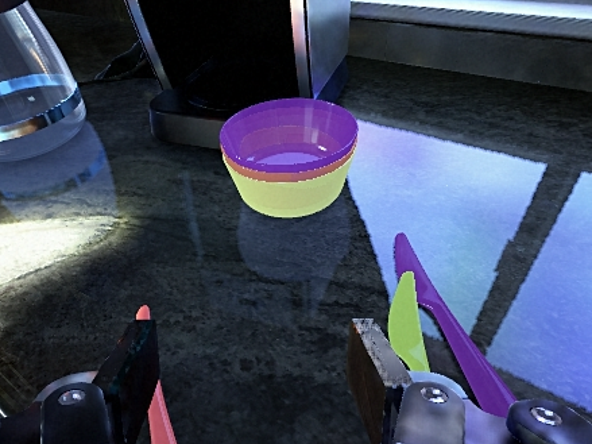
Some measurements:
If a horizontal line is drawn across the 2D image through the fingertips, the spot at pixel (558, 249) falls above it.
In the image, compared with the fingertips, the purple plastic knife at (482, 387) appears lower.
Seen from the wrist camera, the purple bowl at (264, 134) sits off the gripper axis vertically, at 0.058 m up.
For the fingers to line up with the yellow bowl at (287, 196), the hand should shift 0.028 m to the right.
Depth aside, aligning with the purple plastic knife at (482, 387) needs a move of 0.133 m to the right and 0.078 m down.
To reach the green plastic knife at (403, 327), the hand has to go right.
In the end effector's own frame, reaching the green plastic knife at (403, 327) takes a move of 0.100 m to the right, 0.061 m down and 0.127 m forward.
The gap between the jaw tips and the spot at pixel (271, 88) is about 0.423 m.
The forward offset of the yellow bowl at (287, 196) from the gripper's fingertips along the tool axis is 0.224 m.
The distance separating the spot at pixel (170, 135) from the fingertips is 0.406 m.
